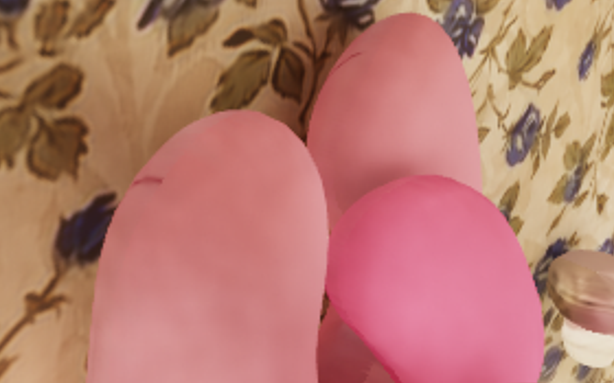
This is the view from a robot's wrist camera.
**Question:** From the viewpoint of this shot, is the spot at pixel x=141, y=375 under 6.7 cm away?
**Answer:** no

**Question:** From where this photo was taken, how far away is the spot at pixel x=516, y=298?
**Answer:** About 15.0 cm.

**Question:** How much deeper does the spot at pixel x=479, y=254 sit in the image than the spot at pixel x=229, y=152?
**Answer:** Roughly 4.5 cm farther from the camera.

**Question:** distance camera the spot at pixel x=275, y=311
**Answer:** The depth is 9.9 cm.

**Question:** Tell me the distance between the camera and the spot at pixel x=178, y=381.
**Answer:** Roughly 9.5 cm.

**Question:** The spot at pixel x=402, y=138 is how far from the camera?
**Answer:** The camera is 14.4 cm from the spot at pixel x=402, y=138.

**Question:** In the actual world, the spot at pixel x=229, y=152 is how far from the spot at pixel x=178, y=381?
**Answer:** It comes to 2.8 cm.

**Question:** Between the spot at pixel x=141, y=375 and the spot at pixel x=275, y=311, how far is it?
**Answer:** approx 1.8 cm

